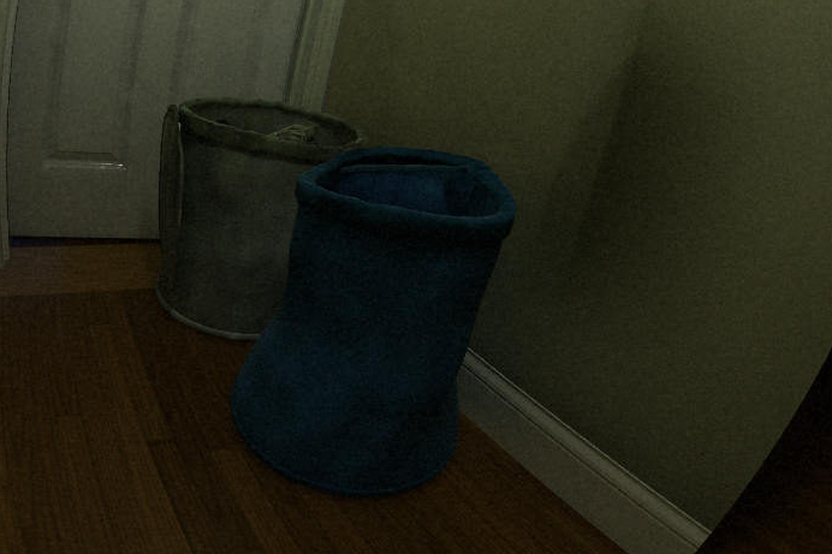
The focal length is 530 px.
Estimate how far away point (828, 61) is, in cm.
53.4
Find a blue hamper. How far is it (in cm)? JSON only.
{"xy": [355, 307], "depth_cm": 72.3}
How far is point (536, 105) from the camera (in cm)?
93.5
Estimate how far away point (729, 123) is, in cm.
66.0
